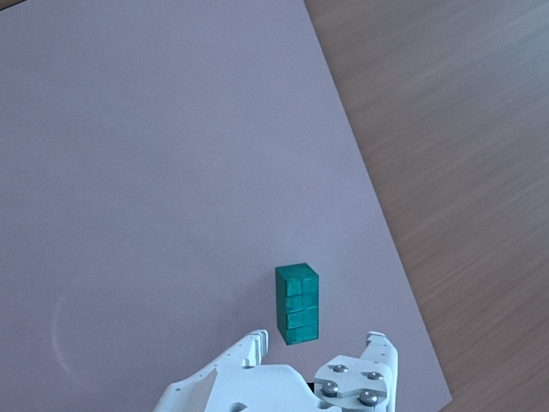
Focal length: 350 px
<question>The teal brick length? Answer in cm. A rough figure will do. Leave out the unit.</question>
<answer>4</answer>
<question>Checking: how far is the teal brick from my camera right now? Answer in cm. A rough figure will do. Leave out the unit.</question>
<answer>19</answer>
